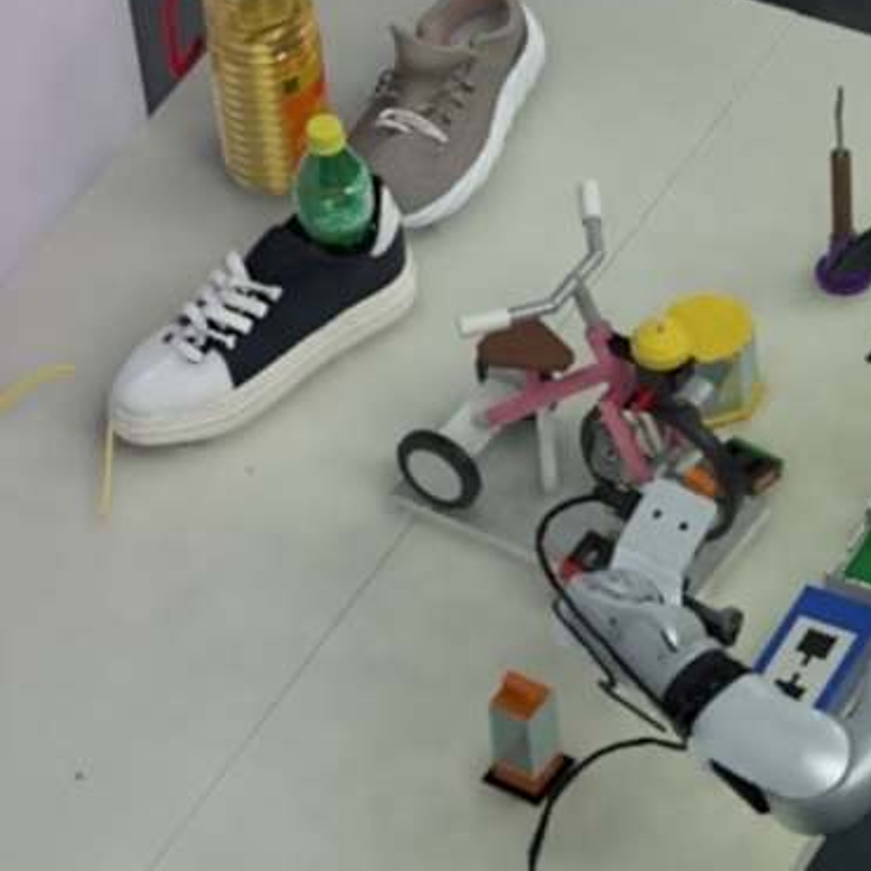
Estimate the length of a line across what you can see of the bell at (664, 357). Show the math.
Actual span: about 6.4 cm
Edge pixels: (660, 317), (669, 403)
Apparent span = sqrt((669 - 660)^2 + (403 - 317)^2) = 86 px
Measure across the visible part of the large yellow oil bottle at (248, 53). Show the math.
Actual span: about 11.9 cm
Edge pixels: (169, 64), (321, 44)
Apparent span = sqrt((321 - 169)^2 + (64 - 44)^2) = 153 px
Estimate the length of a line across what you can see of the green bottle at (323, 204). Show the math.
Actual span: about 5.7 cm
Edge pixels: (295, 208), (372, 198)
Apparent span = sqrt((372 - 295)^2 + (208 - 198)^2) = 78 px
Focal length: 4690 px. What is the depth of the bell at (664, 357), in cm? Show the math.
Distance = focal length * actual span / apparent span = 4690 * 6.4 / 86 = 349.0 cm
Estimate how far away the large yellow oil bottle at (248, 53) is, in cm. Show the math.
Distance = focal length * actual span / apparent span = 4690 * 11.9 / 153 = 364.8 cm
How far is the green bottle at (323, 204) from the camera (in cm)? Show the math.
Distance = focal length * actual span / apparent span = 4690 * 5.7 / 78 = 342.7 cm
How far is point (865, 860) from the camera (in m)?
4.242
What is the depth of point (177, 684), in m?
3.320
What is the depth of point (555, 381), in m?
3.351
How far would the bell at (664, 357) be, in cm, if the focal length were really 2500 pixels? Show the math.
Distance = focal length * actual span / apparent span = 2500 * 6.4 / 86 = 186.0 cm
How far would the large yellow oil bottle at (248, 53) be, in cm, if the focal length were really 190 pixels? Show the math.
Distance = focal length * actual span / apparent span = 190 * 11.9 / 153 = 14.8 cm
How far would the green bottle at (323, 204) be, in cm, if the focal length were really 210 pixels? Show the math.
Distance = focal length * actual span / apparent span = 210 * 5.7 / 78 = 15.3 cm
